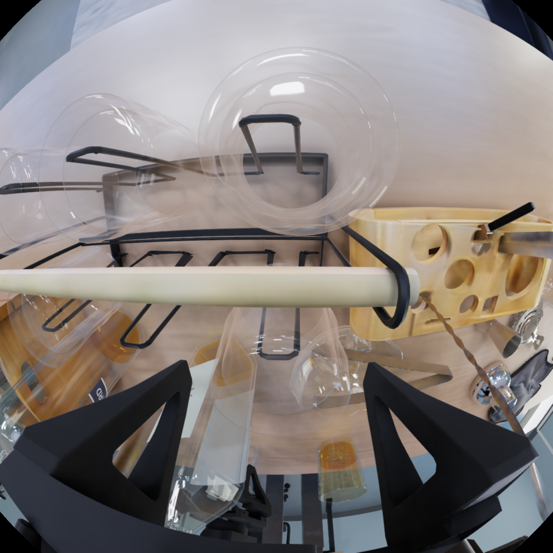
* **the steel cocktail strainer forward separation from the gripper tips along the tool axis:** 13.1 centimetres.
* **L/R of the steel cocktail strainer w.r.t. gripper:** Right.
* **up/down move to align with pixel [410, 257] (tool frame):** 2.7 centimetres up.
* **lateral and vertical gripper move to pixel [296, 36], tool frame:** 1.6 centimetres to the right, 23.7 centimetres up.
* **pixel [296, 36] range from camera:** 16.8 centimetres.
